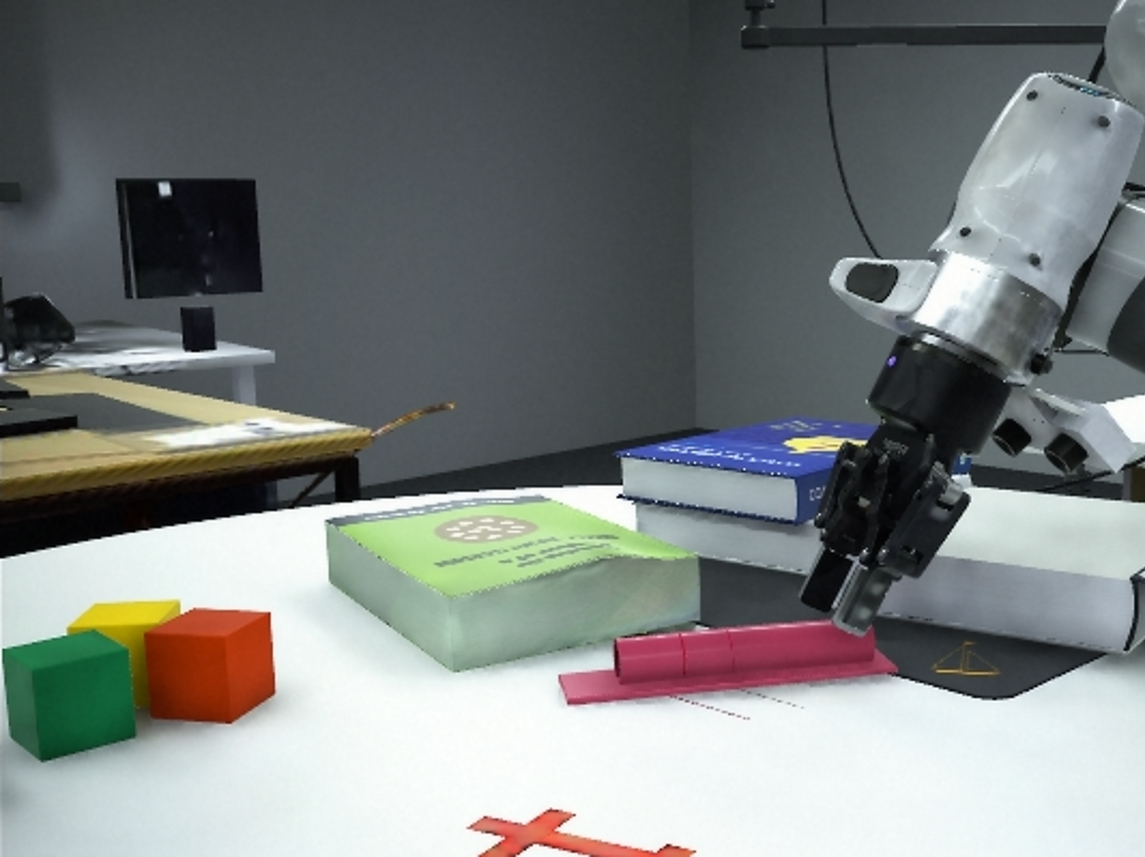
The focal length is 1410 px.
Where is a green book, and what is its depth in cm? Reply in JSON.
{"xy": [559, 565], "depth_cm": 88.4}
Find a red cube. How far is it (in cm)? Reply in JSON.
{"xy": [194, 660], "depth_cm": 77.1}
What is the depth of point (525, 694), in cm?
81.2
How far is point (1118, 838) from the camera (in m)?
0.61
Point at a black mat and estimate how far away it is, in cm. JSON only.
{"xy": [1012, 666], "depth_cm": 83.7}
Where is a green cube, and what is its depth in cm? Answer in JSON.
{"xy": [48, 722], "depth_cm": 72.3}
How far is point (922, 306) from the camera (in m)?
0.82
